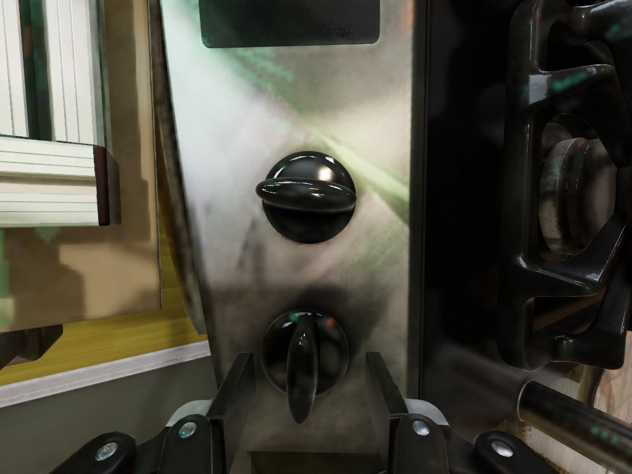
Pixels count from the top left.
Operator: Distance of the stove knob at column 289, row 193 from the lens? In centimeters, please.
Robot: 10.2 cm.
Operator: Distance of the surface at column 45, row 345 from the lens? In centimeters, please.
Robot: 16.9 cm.
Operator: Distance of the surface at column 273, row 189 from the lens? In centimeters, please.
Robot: 10.3 cm.
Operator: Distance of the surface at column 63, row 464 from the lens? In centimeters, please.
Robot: 6.2 cm.
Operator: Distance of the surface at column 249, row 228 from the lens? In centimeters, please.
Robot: 13.3 cm.
